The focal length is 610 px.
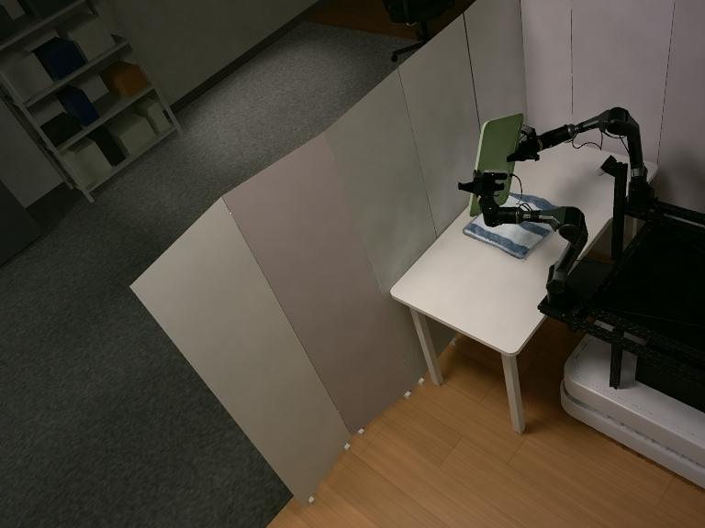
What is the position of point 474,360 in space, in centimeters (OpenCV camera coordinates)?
(62.5, 49.7, 315.5)

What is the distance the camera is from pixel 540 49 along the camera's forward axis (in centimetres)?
273.9

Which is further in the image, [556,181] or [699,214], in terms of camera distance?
[556,181]

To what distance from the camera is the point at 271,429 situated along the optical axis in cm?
245.7

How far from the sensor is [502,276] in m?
2.510

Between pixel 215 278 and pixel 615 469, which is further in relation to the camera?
pixel 615 469

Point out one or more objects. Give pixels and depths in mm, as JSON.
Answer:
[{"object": "green tray", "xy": [490, 146], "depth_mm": 2244}]

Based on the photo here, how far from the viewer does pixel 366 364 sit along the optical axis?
2.784 meters

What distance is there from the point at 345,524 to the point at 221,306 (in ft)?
4.280

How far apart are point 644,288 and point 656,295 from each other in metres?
0.051

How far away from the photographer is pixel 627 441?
2.549 m

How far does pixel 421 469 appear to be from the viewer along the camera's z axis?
2829 mm

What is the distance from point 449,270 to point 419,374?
0.726 meters

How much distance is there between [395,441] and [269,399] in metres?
0.843

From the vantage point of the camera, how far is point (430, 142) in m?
2.480

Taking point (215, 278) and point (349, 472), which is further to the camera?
point (349, 472)

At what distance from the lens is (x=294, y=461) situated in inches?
104.46

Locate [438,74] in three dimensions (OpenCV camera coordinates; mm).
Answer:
(330, -729, 2362)
